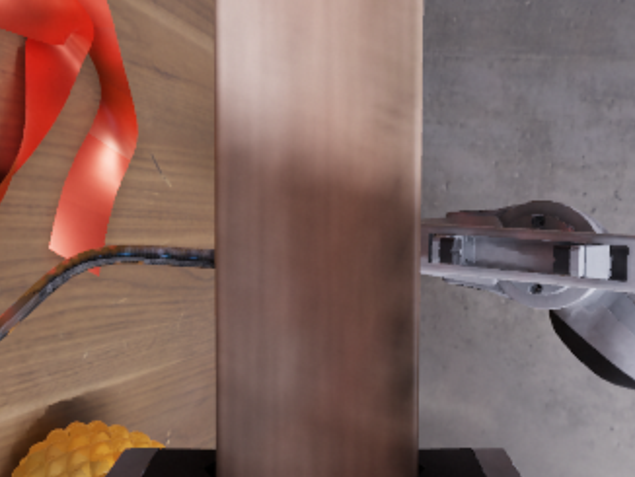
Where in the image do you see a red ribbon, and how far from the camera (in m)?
(65, 16), 0.312 m

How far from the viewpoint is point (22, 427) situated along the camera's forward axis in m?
0.363

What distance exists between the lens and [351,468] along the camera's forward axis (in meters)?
0.077

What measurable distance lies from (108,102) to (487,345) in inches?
29.84

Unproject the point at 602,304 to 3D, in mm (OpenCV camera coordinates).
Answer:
(244, 54, 472)

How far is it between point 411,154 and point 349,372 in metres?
0.030

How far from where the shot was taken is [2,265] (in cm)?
33.1

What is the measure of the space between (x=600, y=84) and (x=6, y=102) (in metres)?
0.876

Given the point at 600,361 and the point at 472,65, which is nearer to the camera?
the point at 600,361

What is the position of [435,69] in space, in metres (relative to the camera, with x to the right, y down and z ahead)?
(0.215, -0.311, 0.973)

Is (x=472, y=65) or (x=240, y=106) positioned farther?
(x=472, y=65)

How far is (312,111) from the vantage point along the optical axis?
2.80 inches

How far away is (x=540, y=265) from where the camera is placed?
380 millimetres

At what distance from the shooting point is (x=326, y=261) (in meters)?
0.074

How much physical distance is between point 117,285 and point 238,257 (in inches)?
14.87

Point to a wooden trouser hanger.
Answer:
(353, 263)

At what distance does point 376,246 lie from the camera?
7.3 centimetres

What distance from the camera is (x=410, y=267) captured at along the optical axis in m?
0.073
